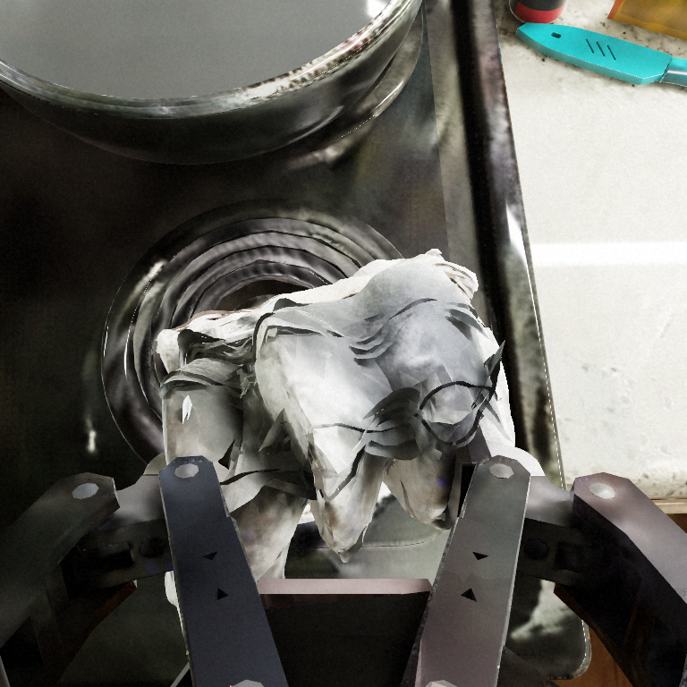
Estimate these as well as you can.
Is it the case that the frying pan seen at (195, 144) is closer to the camera than the spot at (256, 212)? Yes
Tell me the distance from the camera to the spot at (512, 266). Measure in centimetres. Around 31.8 centimeters.
which of the gray cloth seen at (388, 389) and the spot at (261, 633) does the camera see from farther away Looks like the gray cloth seen at (388, 389).
How far away does the spot at (262, 651) sit from the point where this was shot? Measure in centimetres. 8.2 centimeters, roughly.
what is distance of the spot at (69, 200) to the camera
Measure in centimetres. About 34.6 centimeters.
Can you estimate how far the gray cloth seen at (388, 389) is from the frying pan seen at (195, 144)? Measure in centimetres. 19.9 centimeters or so.
Estimate depth: the spot at (336, 632). Measure in centimetres. Roughly 9.3 centimeters from the viewpoint.
Next, the distance between the spot at (261, 633) and the spot at (512, 266). Measure in centimetres. About 26.7 centimeters.
